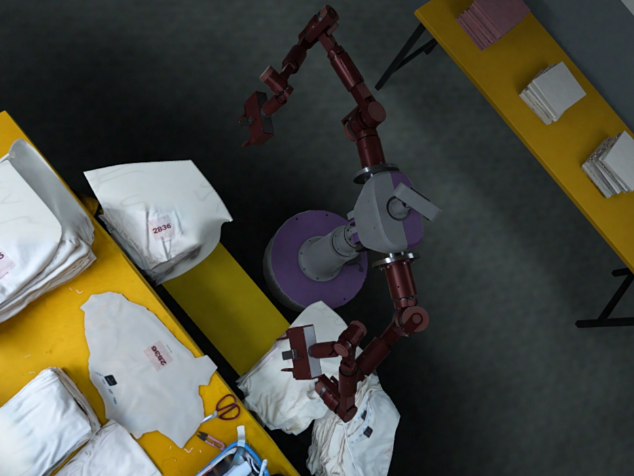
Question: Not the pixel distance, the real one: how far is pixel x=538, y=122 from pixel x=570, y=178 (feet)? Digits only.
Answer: 1.2

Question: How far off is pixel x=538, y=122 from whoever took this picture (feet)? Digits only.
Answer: 8.0

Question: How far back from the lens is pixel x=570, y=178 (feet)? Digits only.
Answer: 7.9

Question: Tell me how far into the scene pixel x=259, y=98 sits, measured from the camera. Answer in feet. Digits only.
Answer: 4.9

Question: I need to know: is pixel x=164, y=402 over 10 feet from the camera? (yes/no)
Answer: No

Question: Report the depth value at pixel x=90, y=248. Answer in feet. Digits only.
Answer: 5.1

